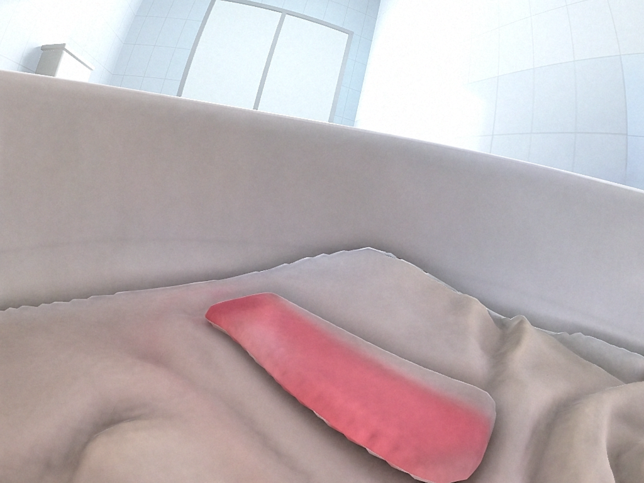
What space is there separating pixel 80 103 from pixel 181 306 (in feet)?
0.333

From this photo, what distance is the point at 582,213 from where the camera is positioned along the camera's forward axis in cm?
10.5

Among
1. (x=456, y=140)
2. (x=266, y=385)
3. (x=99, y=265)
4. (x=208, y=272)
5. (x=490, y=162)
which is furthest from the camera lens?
(x=456, y=140)

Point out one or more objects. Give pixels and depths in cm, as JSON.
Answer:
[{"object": "pink bar", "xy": [327, 377], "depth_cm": 5.6}]

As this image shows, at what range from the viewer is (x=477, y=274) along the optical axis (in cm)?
12.9

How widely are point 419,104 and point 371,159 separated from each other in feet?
5.500

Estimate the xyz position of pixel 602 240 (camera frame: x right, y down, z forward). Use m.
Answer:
(0.143, 0.000, 0.094)

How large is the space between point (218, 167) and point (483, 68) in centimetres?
145.8

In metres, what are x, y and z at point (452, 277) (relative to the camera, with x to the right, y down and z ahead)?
(0.066, 0.018, 0.132)

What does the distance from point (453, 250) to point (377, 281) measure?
0.053m

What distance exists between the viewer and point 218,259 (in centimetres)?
11.9

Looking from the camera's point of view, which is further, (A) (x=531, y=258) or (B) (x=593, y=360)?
(A) (x=531, y=258)

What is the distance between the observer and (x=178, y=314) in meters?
0.083

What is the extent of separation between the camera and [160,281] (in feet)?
0.326

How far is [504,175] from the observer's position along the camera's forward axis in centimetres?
13.3

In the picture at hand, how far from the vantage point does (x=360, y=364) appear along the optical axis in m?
0.063

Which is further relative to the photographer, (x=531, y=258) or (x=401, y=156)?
(x=401, y=156)

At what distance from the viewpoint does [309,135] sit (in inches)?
5.88
